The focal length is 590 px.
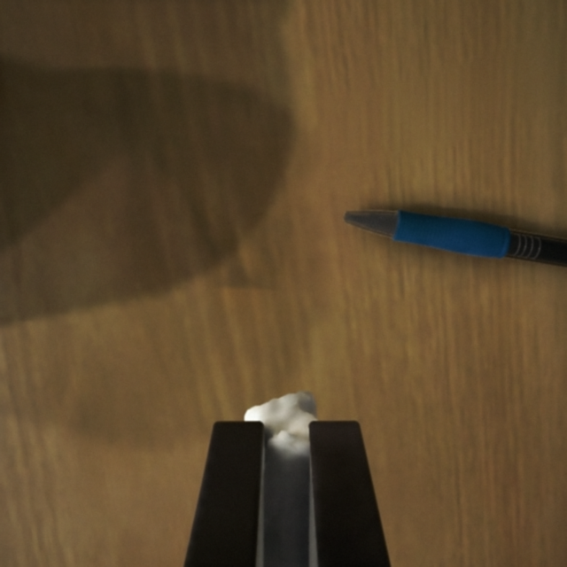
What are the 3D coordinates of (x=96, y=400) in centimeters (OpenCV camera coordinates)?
(-6.8, 4.2, 21.5)

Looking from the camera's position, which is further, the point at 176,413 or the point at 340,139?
the point at 176,413

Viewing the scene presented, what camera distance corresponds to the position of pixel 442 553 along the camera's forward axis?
228mm

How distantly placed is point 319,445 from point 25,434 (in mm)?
175

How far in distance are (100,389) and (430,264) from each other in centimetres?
12.5

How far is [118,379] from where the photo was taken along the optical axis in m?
0.213

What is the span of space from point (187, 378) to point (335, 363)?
5.3cm

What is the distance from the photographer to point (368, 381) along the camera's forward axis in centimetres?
21.3

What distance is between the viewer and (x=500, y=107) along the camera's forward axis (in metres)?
0.192

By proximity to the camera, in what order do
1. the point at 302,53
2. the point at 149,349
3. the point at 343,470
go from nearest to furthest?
the point at 343,470 < the point at 302,53 < the point at 149,349

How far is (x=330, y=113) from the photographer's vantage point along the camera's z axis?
193 millimetres

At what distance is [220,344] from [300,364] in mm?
30

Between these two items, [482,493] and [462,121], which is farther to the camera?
[482,493]

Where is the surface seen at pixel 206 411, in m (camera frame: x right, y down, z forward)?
(-0.028, 0.046, 0.216)

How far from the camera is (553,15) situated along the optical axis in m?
0.186

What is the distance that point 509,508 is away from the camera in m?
0.224

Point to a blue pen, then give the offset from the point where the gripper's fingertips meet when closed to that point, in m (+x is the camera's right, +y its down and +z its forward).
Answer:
[460,231], offset (0.056, -0.046, 0.102)

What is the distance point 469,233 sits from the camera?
19.0 centimetres
